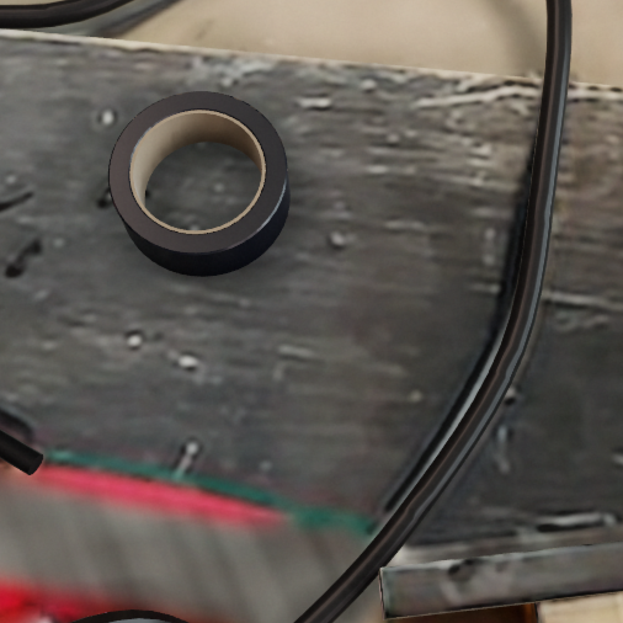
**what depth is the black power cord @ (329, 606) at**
about 25.1 centimeters

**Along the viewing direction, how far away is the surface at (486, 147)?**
about 29.7 centimeters

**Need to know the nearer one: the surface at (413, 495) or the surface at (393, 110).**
the surface at (413, 495)

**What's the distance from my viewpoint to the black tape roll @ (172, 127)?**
about 28.7 centimeters

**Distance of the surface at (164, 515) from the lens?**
about 26.6 centimeters

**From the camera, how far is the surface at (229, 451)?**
about 27.1 centimeters

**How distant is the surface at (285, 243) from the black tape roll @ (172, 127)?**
about 4.4 centimeters

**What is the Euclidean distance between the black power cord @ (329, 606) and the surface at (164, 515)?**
about 4.9 centimeters

